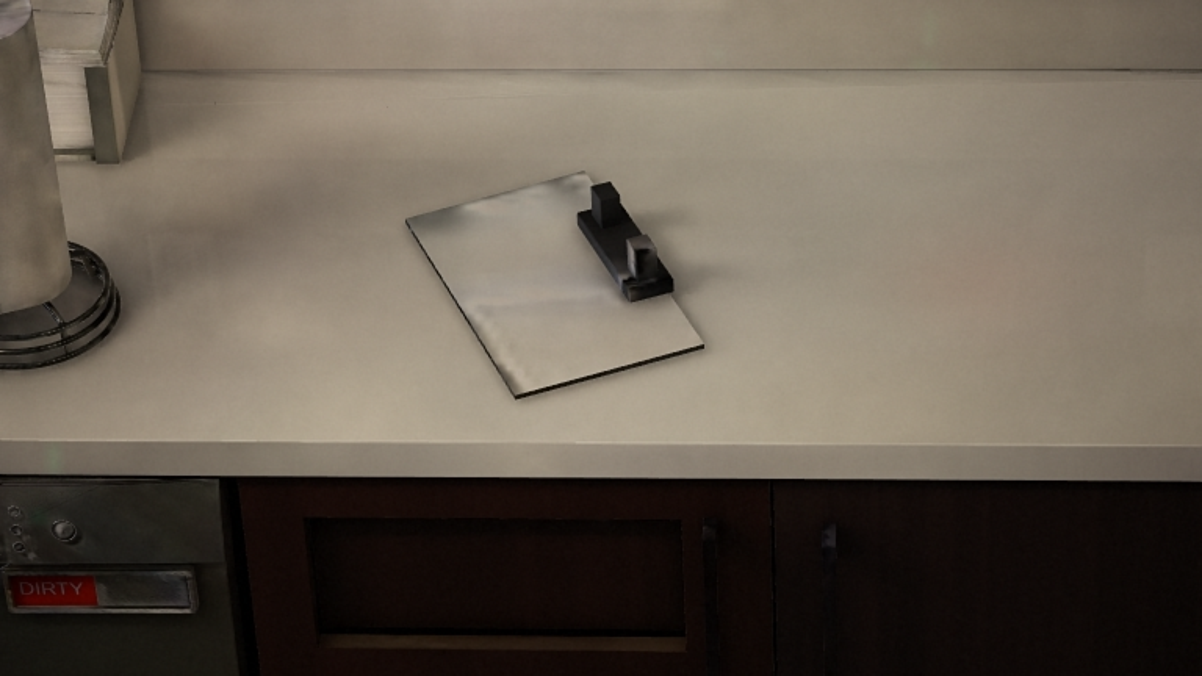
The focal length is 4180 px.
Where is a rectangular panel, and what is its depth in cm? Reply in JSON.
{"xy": [586, 258], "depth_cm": 384.3}
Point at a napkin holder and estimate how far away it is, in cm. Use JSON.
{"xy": [108, 85], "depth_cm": 395.6}
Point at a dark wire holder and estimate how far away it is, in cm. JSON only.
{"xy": [88, 255], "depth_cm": 383.8}
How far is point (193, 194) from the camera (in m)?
3.964
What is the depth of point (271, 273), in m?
3.856
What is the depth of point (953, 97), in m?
4.043
